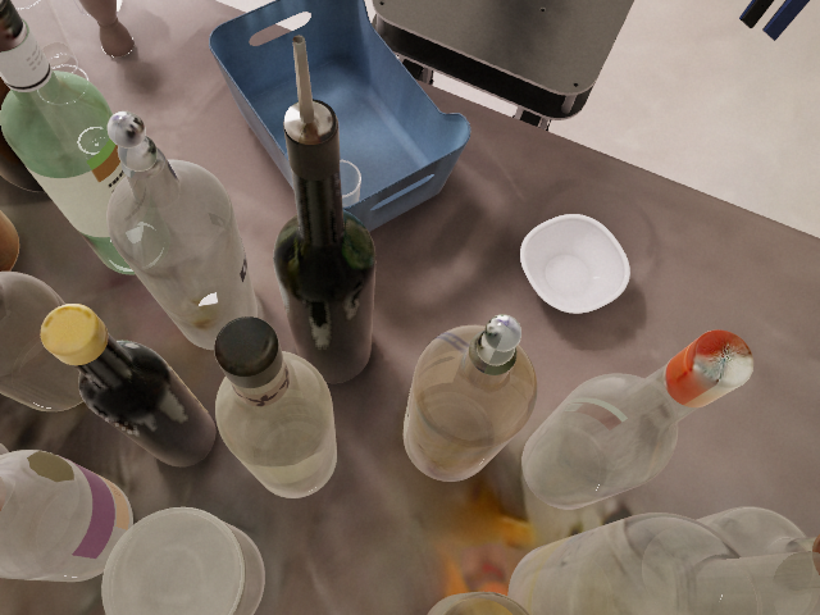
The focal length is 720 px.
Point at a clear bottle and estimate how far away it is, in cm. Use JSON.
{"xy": [610, 427], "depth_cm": 46.2}
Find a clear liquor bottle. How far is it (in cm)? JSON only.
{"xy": [172, 215], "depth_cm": 47.4}
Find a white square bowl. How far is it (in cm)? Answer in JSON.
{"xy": [569, 267], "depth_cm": 72.3}
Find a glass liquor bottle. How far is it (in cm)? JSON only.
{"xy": [454, 440], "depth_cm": 47.8}
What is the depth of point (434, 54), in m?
1.60
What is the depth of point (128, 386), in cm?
45.3
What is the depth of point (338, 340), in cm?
55.2
